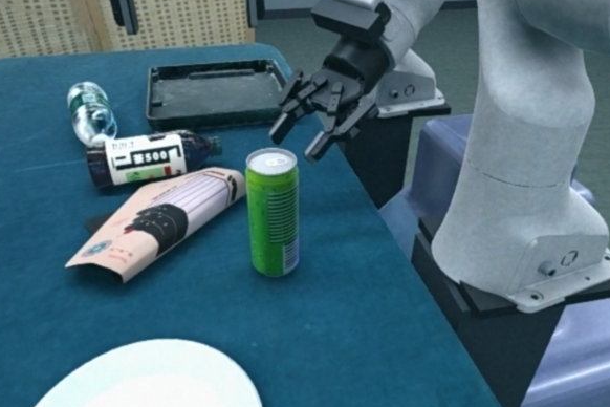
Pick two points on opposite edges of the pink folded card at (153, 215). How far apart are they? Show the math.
True size ≈ 21.4 cm
Edge pixels: (88, 264), (219, 167)
Size in pixels = √((219 − 88)² + (264 − 167)²) = 163 px
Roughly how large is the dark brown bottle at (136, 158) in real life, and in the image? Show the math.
True size ≈ 17.5 cm
Edge pixels: (88, 166), (211, 148)
Size in pixels = √((211 − 88)² + (166 − 148)²) = 124 px
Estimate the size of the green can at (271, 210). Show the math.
True size ≈ 15.1 cm
Edge pixels: (271, 147), (271, 276)
Size in pixels = 276 − 147 = 129 px
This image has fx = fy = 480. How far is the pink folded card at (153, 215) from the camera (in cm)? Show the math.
Depth = focal length × true size / size in pixels = 480 × 21.4 / 163 = 63.0 cm
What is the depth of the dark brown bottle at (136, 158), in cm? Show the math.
Depth = focal length × true size / size in pixels = 480 × 17.5 / 124 = 67.7 cm
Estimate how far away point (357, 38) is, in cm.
56.8
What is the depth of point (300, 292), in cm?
55.0
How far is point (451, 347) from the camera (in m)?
0.492
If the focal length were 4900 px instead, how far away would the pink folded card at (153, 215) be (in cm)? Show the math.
Depth = focal length × true size / size in pixels = 4900 × 21.4 / 163 = 643.3 cm
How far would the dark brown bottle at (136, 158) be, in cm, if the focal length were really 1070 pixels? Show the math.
Depth = focal length × true size / size in pixels = 1070 × 17.5 / 124 = 151.0 cm
